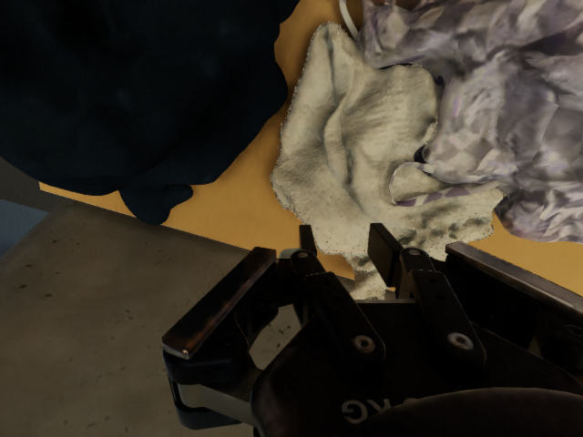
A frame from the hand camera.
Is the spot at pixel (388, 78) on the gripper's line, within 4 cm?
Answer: No
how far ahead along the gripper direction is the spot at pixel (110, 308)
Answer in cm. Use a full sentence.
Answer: Depth-wise, along the approach, the spot at pixel (110, 308) lies in front of the fingers by 3.4 cm.
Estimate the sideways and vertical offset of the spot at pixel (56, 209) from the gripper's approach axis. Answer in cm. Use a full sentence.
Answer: The alignment correction needed for the spot at pixel (56, 209) in the gripper's own frame is 27.9 cm left and 2.3 cm down.
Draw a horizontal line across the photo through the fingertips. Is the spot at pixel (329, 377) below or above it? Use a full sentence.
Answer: The spot at pixel (329, 377) appears below the fingertips in the photo.
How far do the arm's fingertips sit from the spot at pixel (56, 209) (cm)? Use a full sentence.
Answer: The distance separating the spot at pixel (56, 209) from the fingertips is 30.7 cm.
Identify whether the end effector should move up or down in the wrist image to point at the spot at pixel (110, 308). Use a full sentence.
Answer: For pointing at the spot at pixel (110, 308), the required shift in the wrist image is down.
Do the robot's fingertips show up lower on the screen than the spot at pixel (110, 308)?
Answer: No.
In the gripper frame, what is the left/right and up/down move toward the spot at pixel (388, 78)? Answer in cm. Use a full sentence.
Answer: The alignment correction needed for the spot at pixel (388, 78) in the gripper's own frame is 3.7 cm right and 9.5 cm up.
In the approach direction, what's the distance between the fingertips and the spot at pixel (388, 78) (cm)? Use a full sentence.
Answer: The fingertips would come level with the spot at pixel (388, 78) after a forward move of 5.0 cm.
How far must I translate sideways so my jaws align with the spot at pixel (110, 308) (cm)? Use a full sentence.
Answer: For the fingers to line up with the spot at pixel (110, 308), the hand should shift 18.2 cm left.
